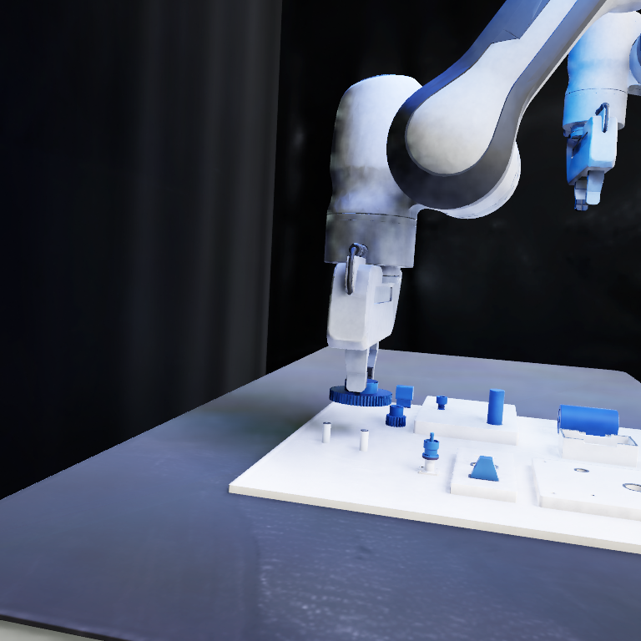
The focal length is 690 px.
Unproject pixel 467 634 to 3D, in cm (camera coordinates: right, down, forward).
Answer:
(7.2, 15.3, 33.8)

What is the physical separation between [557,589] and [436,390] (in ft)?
2.07

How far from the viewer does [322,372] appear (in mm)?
1116

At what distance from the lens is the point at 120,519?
0.45m

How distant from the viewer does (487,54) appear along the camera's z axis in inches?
20.86

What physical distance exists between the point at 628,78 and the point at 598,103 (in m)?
0.07

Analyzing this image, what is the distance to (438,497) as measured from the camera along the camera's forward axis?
521mm

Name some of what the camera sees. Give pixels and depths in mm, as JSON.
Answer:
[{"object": "small blue block", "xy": [482, 472], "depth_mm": 543}, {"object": "large blue gear", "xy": [377, 398], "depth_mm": 662}, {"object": "blue peg", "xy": [496, 413], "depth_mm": 718}]

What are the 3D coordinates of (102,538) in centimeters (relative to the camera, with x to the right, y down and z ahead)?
(-13.3, 13.3, 42.3)

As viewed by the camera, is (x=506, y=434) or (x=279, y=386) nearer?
(x=506, y=434)

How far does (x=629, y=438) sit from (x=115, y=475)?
0.48m

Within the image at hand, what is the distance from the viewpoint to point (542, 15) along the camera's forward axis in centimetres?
52.2

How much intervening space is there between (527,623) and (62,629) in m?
0.23

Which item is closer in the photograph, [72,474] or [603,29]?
[72,474]

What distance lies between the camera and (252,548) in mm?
422

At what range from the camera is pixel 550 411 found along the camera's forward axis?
2.987 ft

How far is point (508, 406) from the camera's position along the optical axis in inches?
32.38

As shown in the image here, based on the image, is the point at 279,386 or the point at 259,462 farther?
the point at 279,386
